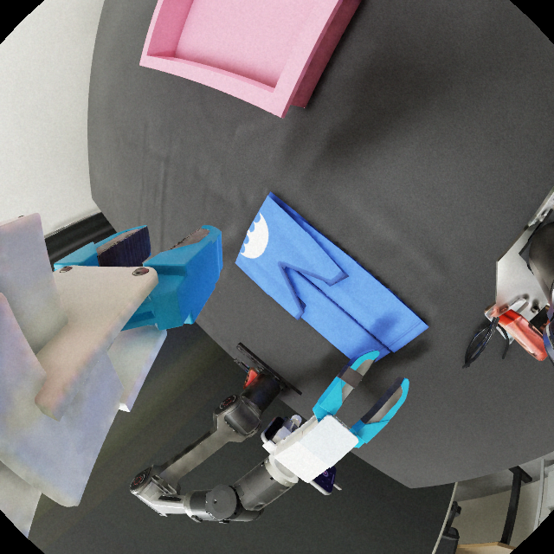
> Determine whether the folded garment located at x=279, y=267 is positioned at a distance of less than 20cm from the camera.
no
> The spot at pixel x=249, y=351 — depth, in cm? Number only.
60.6
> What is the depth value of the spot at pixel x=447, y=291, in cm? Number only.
26.9
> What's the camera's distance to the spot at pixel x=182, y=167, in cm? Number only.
45.3
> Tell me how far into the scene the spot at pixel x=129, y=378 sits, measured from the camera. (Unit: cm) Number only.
7.5
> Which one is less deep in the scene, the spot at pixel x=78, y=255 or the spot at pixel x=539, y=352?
spot at pixel x=78, y=255
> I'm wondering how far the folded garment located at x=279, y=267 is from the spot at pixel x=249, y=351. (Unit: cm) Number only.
29.9
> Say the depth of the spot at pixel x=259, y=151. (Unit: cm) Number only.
34.0
